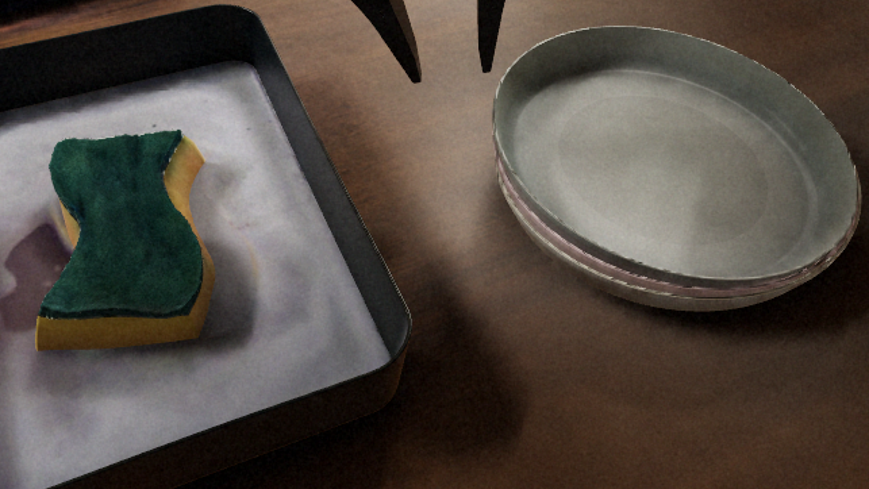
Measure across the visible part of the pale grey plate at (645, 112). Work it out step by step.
Physical span ≈ 18.6 cm
Edge pixels: (494, 98), (853, 218)
Span in pixels = √((853 − 494)² + (218 − 98)²) = 379 px
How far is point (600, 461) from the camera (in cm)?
34.3
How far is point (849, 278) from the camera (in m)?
0.414
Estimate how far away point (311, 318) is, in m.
0.372
